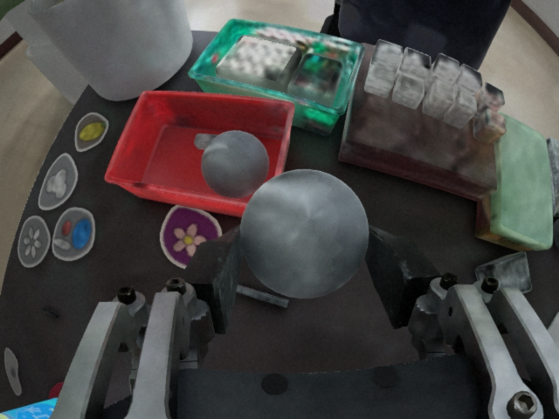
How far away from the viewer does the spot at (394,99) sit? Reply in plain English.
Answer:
Seen from the camera, the spot at (394,99) lies at a depth of 22.3 centimeters.
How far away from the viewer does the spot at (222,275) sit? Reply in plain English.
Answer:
Seen from the camera, the spot at (222,275) lies at a depth of 8.0 centimeters.
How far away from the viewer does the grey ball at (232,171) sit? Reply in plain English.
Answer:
Seen from the camera, the grey ball at (232,171) lies at a depth of 19.5 centimeters.
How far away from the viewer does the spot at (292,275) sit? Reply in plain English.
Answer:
Seen from the camera, the spot at (292,275) lies at a depth of 9.7 centimeters.
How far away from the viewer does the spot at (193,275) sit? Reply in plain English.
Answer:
Seen from the camera, the spot at (193,275) lies at a depth of 7.8 centimeters.
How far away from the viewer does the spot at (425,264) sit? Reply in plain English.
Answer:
Seen from the camera, the spot at (425,264) lies at a depth of 8.0 centimeters.
